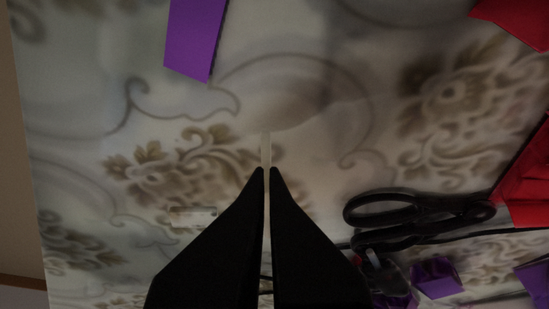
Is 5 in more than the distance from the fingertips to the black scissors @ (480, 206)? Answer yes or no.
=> no
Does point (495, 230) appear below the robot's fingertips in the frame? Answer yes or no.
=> yes
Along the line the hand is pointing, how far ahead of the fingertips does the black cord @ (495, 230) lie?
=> about 2.7 in
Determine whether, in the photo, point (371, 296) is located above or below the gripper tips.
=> below
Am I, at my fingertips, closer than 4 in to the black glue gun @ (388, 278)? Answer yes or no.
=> no
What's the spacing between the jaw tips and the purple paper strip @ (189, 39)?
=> about 3.3 in
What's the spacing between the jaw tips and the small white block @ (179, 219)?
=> about 6.3 in
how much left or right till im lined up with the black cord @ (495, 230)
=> right by 8.0 in
